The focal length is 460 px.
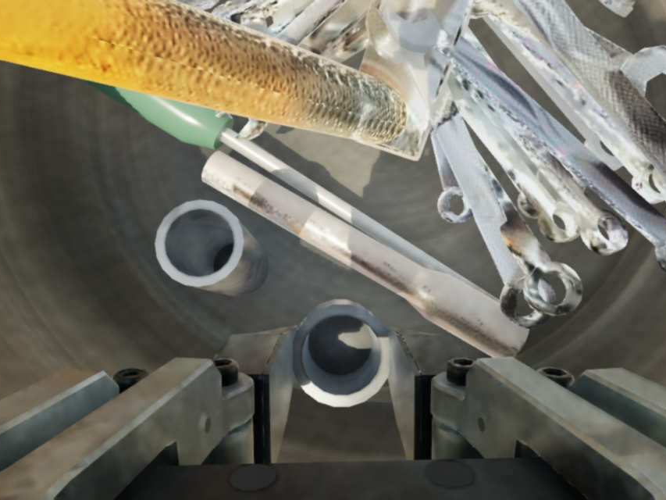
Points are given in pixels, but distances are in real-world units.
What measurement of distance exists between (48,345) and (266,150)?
0.127 m

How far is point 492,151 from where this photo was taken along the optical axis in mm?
197

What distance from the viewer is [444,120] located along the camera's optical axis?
184mm

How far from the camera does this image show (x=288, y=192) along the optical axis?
209 mm

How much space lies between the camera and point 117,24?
0.113m

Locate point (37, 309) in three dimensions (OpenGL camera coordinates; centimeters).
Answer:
(-10.7, -2.2, -16.8)

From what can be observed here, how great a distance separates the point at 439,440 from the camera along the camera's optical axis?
2.82 inches

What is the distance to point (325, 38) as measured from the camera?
19.0 cm

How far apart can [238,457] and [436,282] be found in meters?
0.143

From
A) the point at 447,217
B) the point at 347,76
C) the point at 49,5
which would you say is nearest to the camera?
the point at 49,5

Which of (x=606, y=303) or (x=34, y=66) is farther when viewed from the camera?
(x=606, y=303)

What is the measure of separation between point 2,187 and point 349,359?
0.496ft

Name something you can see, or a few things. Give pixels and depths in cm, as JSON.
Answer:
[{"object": "rust-stained metal bar", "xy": [441, 307], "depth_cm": 19.7}, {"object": "spanner", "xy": [440, 116], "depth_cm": 18.3}, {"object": "short grey hollow cylinder", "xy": [328, 356], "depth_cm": 14.3}]

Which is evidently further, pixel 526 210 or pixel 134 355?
pixel 526 210

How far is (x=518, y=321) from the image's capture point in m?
0.194

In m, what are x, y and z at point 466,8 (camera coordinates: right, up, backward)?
(0.051, 0.092, -0.175)

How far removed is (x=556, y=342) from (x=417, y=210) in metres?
0.087

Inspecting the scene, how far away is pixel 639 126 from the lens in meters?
0.177
